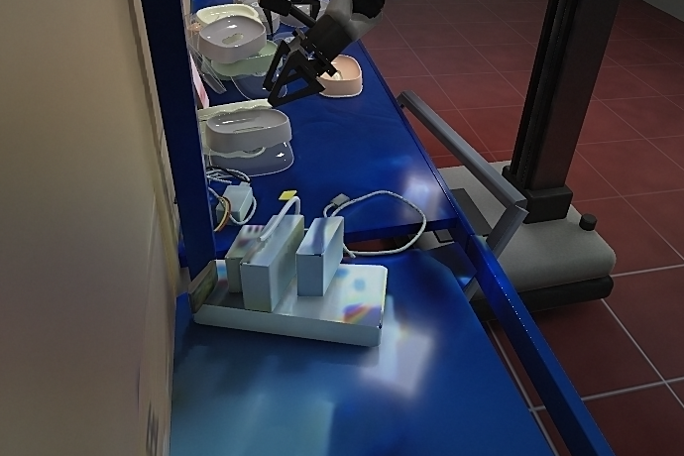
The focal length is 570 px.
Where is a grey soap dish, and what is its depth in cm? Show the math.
Pixel: (222, 141)
Edges: (205, 136), (290, 124)
Span in the image = √((290 − 205)² + (136 − 124)²) = 86 px
Physical span ≈ 13.6 cm
Distance from the camera = focal length × physical span ÷ span in the image = 570 × 13.6 ÷ 86 = 90.1 cm
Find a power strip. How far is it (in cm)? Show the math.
Pixel: (310, 269)
Edges: (209, 262), (385, 285)
Span in the image = √((385 − 209)² + (285 − 262)²) = 177 px
Physical span ≈ 20.4 cm
Distance from the camera = focal length × physical span ÷ span in the image = 570 × 20.4 ÷ 177 = 65.7 cm
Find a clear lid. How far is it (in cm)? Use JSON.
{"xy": [273, 164], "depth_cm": 90.2}
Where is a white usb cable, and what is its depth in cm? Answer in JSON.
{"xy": [340, 204], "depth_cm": 84.1}
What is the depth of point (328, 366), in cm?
61.6
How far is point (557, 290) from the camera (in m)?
1.40
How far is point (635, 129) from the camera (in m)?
2.36
